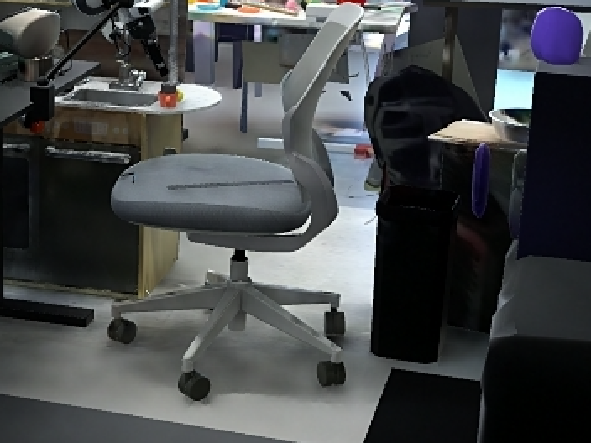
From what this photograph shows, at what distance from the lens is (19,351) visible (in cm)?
327.0

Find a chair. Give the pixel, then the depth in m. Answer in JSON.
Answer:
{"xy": [220, 212], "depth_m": 2.971}

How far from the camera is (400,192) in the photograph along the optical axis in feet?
11.239

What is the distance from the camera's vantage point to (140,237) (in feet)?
11.711

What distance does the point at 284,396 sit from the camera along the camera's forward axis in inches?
122.47

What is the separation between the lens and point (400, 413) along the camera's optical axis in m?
3.058

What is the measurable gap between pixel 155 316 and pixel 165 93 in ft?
2.019

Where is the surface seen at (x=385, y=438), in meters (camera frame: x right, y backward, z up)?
(0.200, -2.932, -0.486)

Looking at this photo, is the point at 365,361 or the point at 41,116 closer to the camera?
the point at 41,116

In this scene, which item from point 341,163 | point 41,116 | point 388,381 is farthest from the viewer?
point 341,163

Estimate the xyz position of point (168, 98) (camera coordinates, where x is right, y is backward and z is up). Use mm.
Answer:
(-343, -3468, 334)

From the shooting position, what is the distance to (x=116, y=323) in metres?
3.323

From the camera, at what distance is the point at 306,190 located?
3018mm

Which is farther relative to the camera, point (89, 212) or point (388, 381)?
point (89, 212)

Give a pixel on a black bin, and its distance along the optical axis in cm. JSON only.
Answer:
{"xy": [427, 245], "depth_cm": 325.2}

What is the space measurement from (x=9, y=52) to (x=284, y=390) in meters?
1.049

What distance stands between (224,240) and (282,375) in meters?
0.387

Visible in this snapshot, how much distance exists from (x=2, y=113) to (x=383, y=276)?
108.3 cm

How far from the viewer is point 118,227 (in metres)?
3.581
